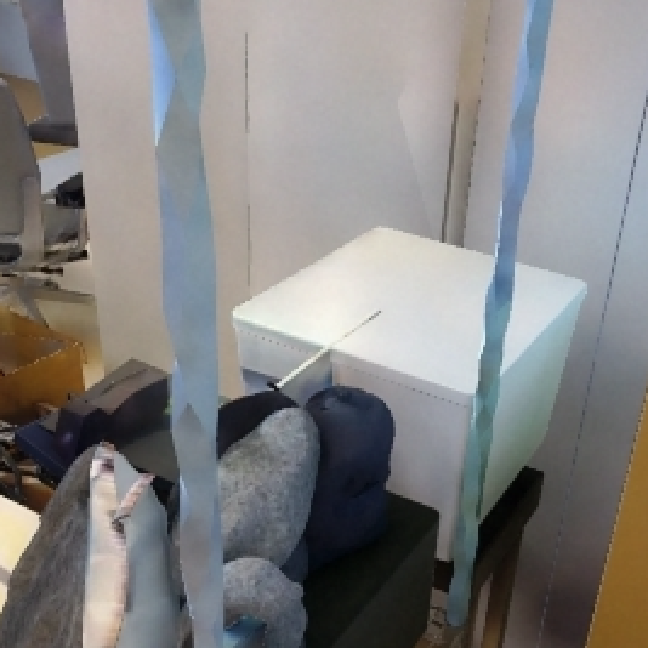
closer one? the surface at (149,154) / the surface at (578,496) The surface at (578,496).
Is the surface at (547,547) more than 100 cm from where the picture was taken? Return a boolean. True
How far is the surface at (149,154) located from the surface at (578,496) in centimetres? 114 cm.
